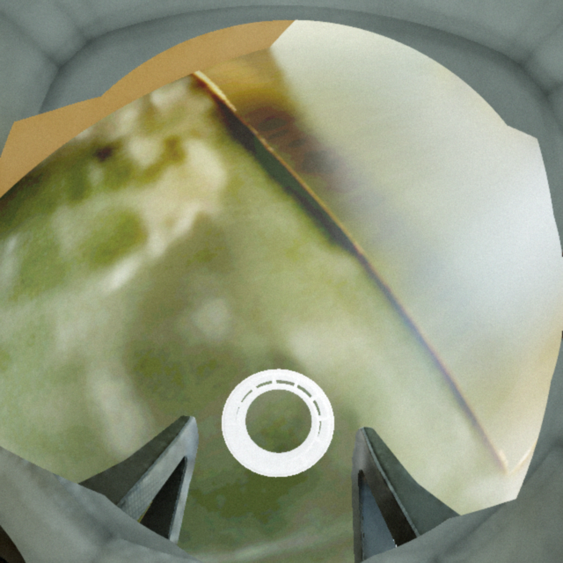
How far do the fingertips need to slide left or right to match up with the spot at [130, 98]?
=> 139 millimetres to the left
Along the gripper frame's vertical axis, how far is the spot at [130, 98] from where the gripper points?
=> 162 millimetres up
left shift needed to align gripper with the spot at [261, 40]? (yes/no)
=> yes
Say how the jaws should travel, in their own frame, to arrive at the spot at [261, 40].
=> 30 millimetres to the left; 226 millimetres up; 223 millimetres forward
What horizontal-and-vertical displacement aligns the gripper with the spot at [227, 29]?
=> 49 millimetres to the left; 208 millimetres up
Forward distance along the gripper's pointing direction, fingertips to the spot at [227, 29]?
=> ~156 millimetres
